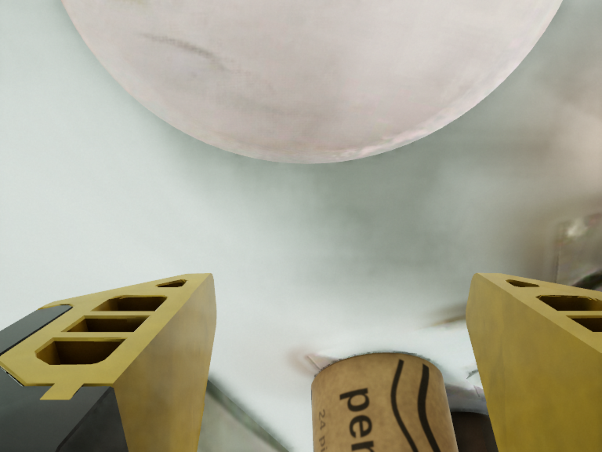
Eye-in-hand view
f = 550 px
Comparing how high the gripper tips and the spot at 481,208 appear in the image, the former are lower.
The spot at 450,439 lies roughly 6.0 inches from the fingertips.
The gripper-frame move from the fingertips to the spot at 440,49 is 0.9 inches to the right, 2.0 inches up and 1.0 inches forward.
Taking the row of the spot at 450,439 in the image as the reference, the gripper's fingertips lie above it.
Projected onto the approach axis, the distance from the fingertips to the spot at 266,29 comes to 0.9 inches.
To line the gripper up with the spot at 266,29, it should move 0.7 inches to the left and 2.2 inches up.
